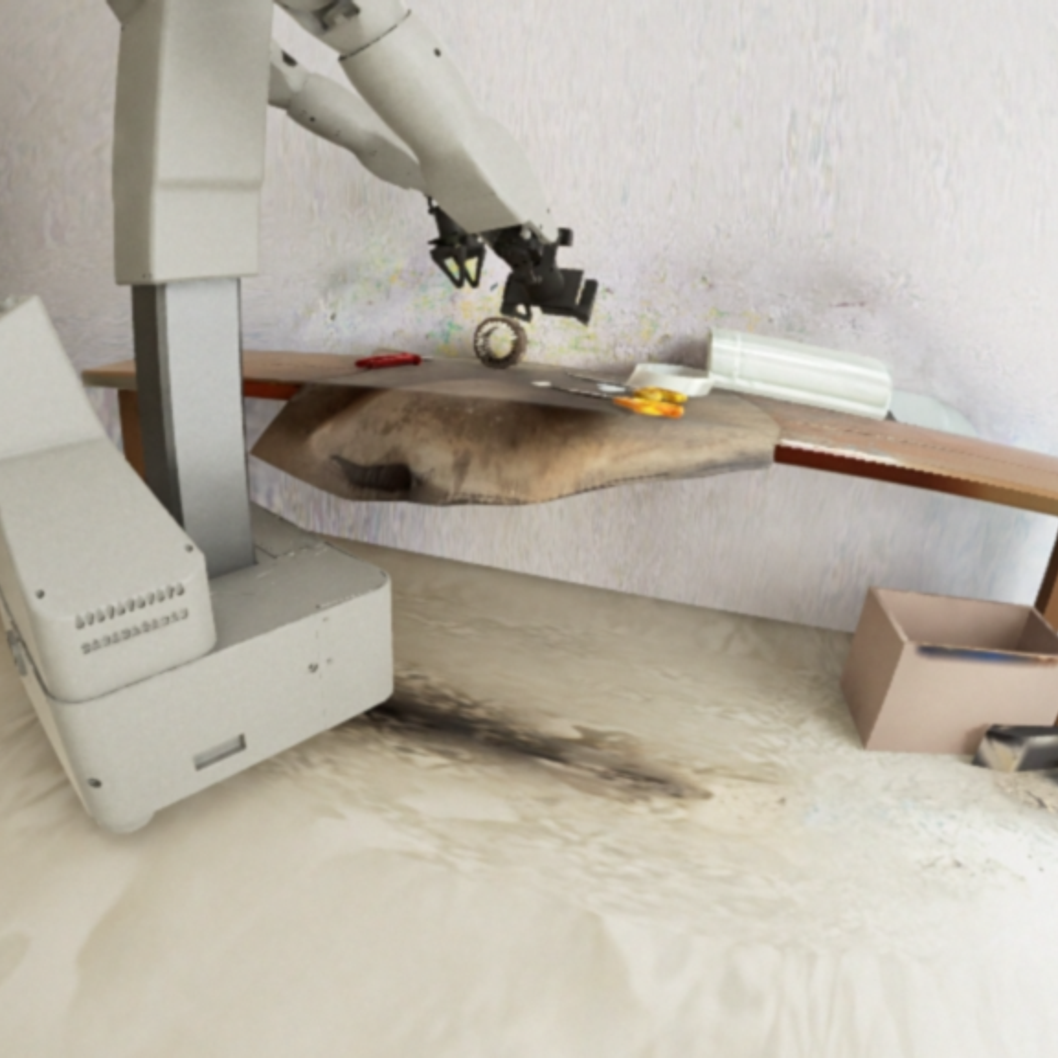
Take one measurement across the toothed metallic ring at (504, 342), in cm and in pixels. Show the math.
Actual size ≈ 10.4 cm
Edges: (473, 342), (527, 342)
Size in the image = 527 - 473 = 54 px
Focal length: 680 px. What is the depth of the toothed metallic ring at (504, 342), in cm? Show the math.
Depth = focal length · actual size / size in the image = 680 · 10.4 / 54 = 131.0 cm
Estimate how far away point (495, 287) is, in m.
1.34
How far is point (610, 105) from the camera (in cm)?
112.3
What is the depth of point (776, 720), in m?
1.04
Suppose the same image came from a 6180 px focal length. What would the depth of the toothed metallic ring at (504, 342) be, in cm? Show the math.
Depth = focal length · actual size / size in the image = 6180 · 10.4 / 54 = 1190.2 cm
